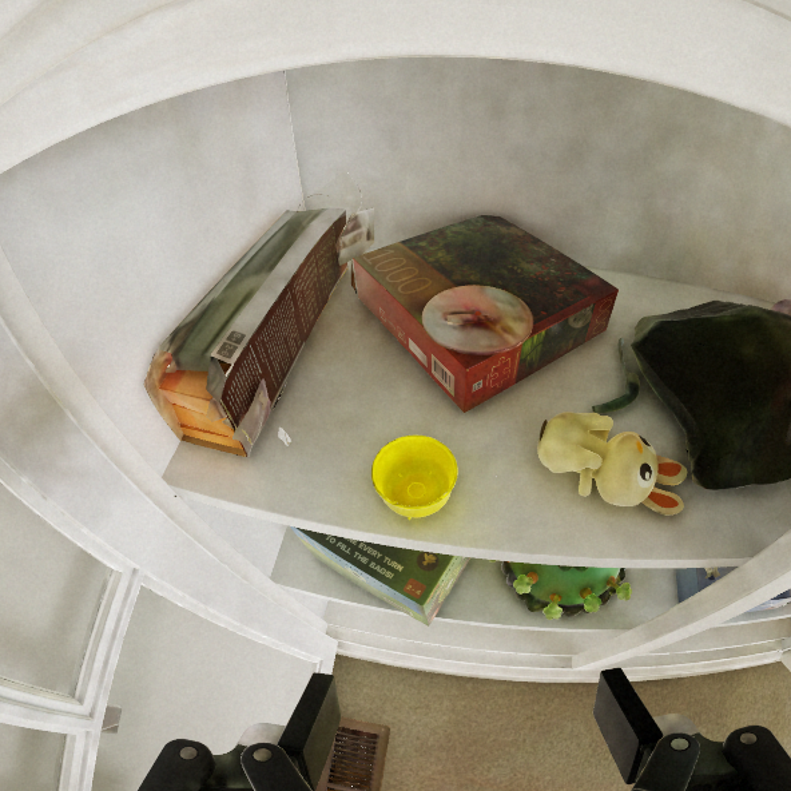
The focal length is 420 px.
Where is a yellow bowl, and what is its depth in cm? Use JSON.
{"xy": [406, 466], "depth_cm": 31.7}
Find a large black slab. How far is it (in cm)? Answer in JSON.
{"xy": [740, 401], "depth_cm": 28.6}
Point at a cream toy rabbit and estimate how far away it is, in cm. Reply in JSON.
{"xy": [619, 477], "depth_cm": 27.7}
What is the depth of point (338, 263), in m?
0.48
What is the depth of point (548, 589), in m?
0.48
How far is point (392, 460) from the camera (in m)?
0.31
